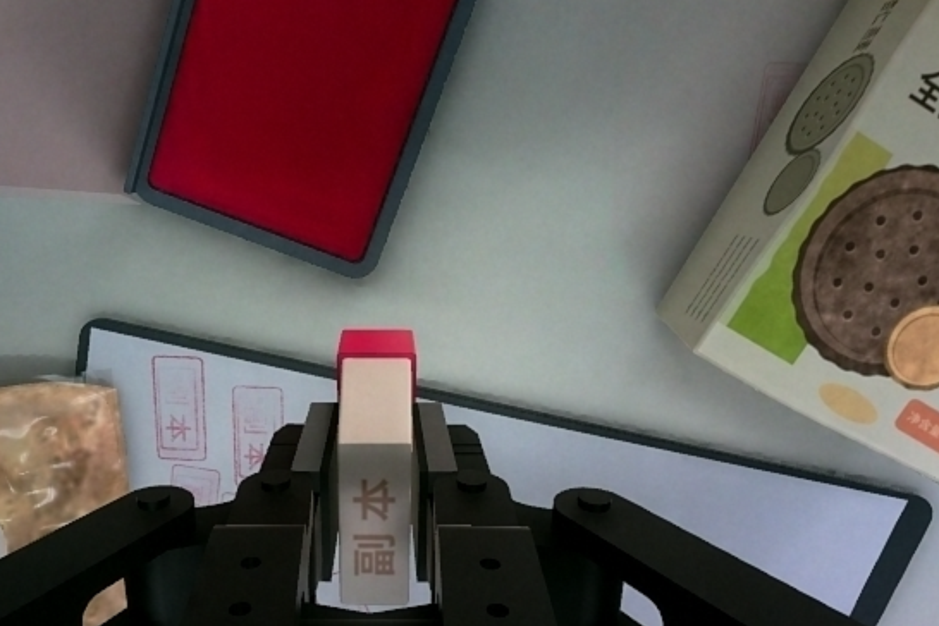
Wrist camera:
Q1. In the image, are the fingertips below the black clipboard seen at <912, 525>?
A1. no

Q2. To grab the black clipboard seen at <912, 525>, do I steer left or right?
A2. right

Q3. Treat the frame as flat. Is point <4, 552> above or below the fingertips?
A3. below

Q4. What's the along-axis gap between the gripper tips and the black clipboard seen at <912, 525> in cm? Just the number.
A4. 9.8

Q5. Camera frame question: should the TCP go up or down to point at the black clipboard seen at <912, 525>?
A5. down

